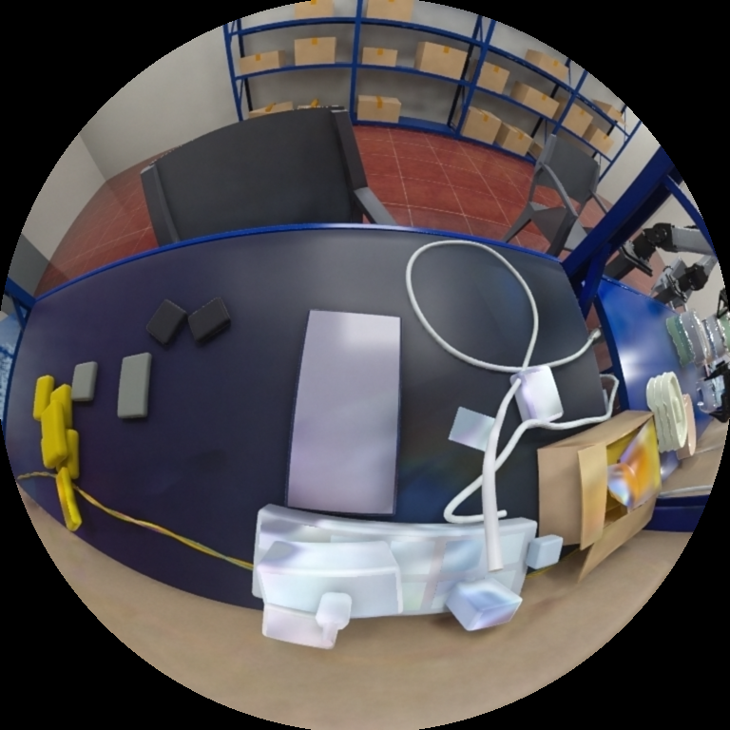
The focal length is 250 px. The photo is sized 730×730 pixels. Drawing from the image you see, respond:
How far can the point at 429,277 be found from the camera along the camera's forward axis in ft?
0.816

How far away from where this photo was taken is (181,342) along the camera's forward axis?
0.675 feet

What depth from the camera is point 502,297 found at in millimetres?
250

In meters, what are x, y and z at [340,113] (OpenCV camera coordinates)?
(-0.050, -0.517, 0.338)

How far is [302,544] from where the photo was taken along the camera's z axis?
0.135 metres

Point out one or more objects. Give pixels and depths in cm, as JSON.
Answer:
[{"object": "small cardboard box", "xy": [586, 483], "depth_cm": 13.6}, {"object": "armchair", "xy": [556, 159], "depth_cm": 72.5}, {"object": "power strip", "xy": [328, 565], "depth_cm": 10.7}, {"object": "pale lavender slab", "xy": [354, 356], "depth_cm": 20.4}, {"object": "charger", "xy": [541, 403], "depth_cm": 19.3}]

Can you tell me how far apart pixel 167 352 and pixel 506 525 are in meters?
0.347

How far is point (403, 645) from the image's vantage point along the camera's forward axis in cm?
9.9

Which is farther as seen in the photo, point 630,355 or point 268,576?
point 630,355

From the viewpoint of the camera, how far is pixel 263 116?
0.313 m

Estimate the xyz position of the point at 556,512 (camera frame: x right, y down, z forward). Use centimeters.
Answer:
(18.1, 14.0, 16.3)

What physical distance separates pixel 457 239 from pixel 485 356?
16.0 cm

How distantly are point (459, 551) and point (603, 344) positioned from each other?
1.933 metres

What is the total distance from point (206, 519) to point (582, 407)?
400mm

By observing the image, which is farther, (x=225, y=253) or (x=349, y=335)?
(x=225, y=253)

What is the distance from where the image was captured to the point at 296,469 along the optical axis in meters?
0.173

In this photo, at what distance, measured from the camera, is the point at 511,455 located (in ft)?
0.642

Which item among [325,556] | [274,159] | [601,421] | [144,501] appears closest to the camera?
[325,556]
